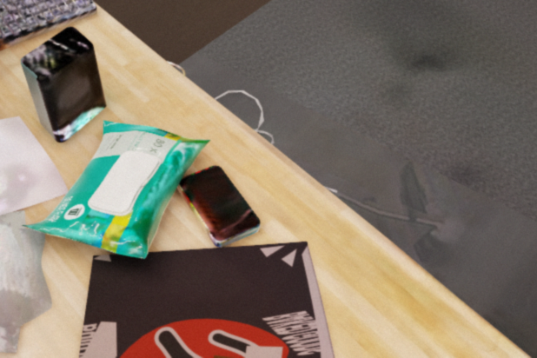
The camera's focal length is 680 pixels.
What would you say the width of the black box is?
11.0 cm.
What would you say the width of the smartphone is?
7.5 cm.
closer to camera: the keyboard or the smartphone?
The smartphone.
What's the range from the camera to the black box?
105.3 cm.
